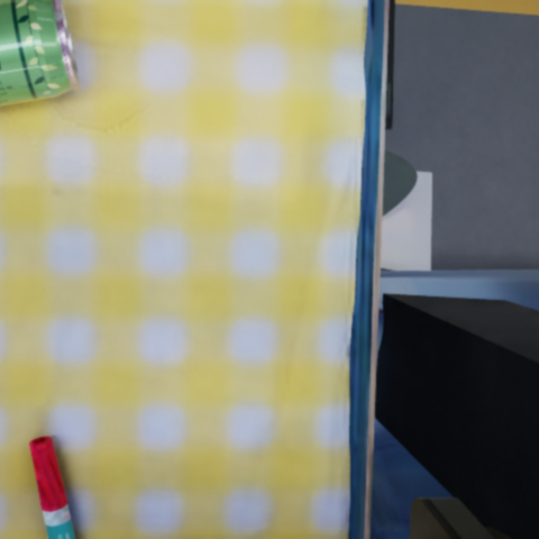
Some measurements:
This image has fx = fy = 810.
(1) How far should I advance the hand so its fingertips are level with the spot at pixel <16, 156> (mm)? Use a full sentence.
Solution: Along the gripper's pointing direction, the spot at pixel <16, 156> lies ahead of the fingertips by 343 millimetres.
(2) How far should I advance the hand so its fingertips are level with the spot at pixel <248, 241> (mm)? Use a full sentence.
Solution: Along the gripper's pointing direction, the spot at pixel <248, 241> lies ahead of the fingertips by 346 millimetres.
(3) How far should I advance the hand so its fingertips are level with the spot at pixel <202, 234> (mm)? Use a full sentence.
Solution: Along the gripper's pointing direction, the spot at pixel <202, 234> lies ahead of the fingertips by 346 millimetres.
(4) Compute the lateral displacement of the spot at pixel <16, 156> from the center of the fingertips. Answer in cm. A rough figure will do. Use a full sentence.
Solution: The side-to-side move that centers the gripper on the spot at pixel <16, 156> is 9 centimetres to the left.
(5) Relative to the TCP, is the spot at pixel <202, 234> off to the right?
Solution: yes
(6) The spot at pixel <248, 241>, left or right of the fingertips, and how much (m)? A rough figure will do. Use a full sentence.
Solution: With respect to the gripper tips, the lateral displacement of the spot at pixel <248, 241> is 0.05 metres to the right.
